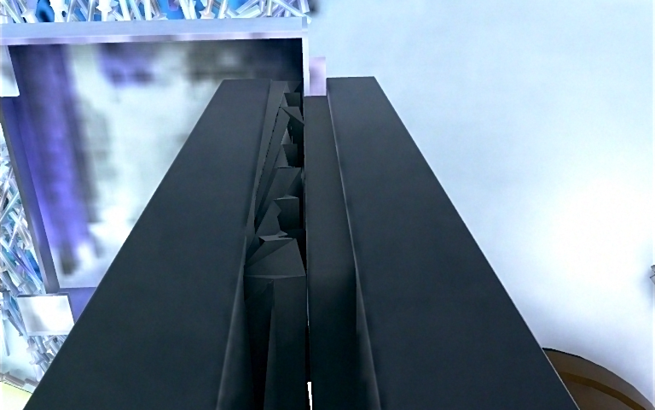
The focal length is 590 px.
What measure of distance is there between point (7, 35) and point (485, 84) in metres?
0.136

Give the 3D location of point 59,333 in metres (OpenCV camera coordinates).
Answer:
(-0.039, 0.019, 0.086)

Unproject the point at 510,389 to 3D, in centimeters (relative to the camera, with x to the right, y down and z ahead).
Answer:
(0.8, 0.8, 2.5)

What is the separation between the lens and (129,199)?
8.9 cm

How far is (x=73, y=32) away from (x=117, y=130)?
0.017 m

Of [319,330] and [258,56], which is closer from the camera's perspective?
[319,330]

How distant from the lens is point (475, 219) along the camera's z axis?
0.189 meters

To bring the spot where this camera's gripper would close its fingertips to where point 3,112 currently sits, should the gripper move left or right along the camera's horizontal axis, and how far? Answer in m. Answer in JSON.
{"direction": "left", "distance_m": 0.040}

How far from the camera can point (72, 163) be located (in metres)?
0.087

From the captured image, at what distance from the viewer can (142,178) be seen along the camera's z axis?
0.088 meters

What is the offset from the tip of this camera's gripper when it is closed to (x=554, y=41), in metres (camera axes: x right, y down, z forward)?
(0.068, -0.043, 0.085)

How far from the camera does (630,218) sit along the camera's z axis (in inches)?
7.07

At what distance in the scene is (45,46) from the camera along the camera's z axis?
79mm

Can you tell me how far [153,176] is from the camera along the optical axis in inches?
3.46

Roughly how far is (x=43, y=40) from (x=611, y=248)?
0.170 metres

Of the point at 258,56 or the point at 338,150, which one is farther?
the point at 258,56

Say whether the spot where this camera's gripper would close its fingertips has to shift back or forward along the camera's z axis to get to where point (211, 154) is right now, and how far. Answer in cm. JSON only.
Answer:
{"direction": "back", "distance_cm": 3.1}

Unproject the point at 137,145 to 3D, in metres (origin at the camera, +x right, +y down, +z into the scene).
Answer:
(-0.028, -0.009, 0.086)

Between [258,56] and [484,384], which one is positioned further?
[258,56]

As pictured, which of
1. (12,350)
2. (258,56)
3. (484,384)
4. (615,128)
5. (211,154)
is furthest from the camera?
(12,350)

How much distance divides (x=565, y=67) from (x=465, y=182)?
0.143 ft

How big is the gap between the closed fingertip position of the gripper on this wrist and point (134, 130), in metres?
0.025

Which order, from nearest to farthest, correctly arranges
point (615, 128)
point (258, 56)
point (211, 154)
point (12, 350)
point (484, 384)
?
point (484, 384) < point (211, 154) < point (258, 56) < point (615, 128) < point (12, 350)

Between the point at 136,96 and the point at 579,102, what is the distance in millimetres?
135

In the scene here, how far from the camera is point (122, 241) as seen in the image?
0.092 metres

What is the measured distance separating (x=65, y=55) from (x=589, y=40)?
142 millimetres

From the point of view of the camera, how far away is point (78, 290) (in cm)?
9.5
